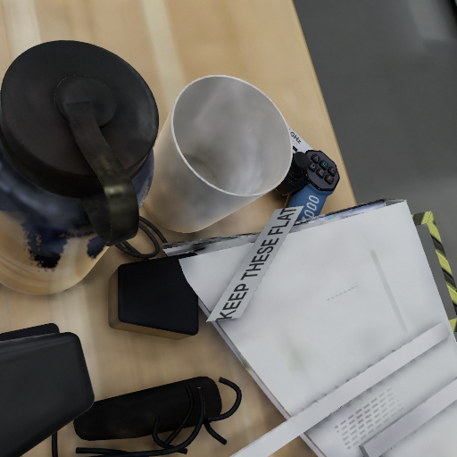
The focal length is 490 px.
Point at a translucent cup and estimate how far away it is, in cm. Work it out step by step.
Position in the image: (228, 156)
Edges: (187, 232), (254, 85)
Size in the image = √((254 - 187)² + (232 - 85)²) = 162 px
Physical size ≈ 13.4 cm
Depth = focal length · physical size / size in the image = 490 · 13.4 / 162 = 40.5 cm
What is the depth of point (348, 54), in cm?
219.3
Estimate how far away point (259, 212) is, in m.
0.492
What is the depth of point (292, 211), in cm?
43.9
